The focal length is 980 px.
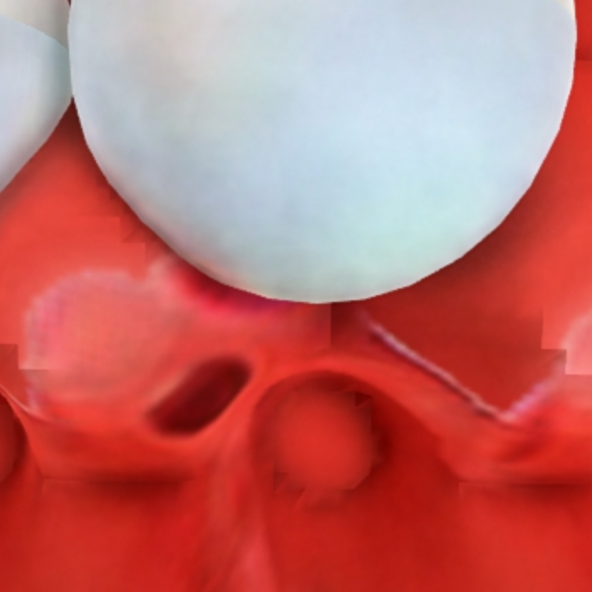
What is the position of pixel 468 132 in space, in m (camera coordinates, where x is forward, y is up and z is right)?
(0.068, 0.011, 0.012)

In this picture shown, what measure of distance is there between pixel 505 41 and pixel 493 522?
0.190ft

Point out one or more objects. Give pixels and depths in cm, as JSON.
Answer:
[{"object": "white egg", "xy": [336, 103], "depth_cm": 6.4}]

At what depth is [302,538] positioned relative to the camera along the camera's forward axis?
12.1 centimetres

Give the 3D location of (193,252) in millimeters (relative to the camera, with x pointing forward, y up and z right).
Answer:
(80, 4, -8)

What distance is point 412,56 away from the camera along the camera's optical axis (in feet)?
0.208

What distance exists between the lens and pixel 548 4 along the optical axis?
0.228 ft

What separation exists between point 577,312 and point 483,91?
0.024m

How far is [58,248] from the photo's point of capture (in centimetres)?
8.1

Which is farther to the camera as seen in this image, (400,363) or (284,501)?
(284,501)

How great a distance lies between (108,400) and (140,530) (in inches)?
0.90

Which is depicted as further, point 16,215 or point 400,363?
point 400,363

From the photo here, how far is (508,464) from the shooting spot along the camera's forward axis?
10.4cm

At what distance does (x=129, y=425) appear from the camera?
0.306ft

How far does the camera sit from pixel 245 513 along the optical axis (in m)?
0.118

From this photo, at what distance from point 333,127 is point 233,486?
63mm

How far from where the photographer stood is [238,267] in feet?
0.256

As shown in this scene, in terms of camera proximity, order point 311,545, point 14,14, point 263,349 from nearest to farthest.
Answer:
point 14,14 → point 263,349 → point 311,545
